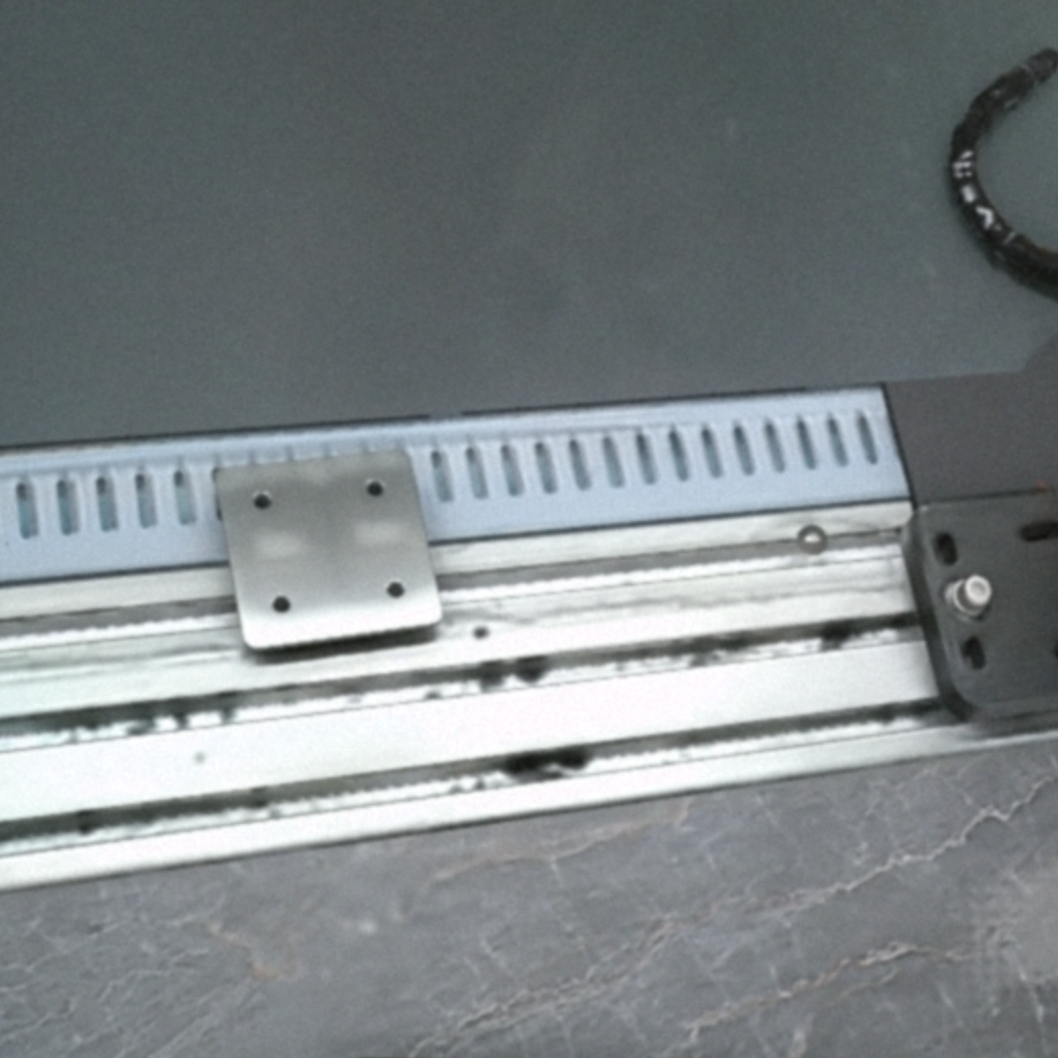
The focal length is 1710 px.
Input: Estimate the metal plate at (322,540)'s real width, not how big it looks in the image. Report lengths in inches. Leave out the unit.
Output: 2.3
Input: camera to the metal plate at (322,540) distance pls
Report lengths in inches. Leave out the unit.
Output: 19.9
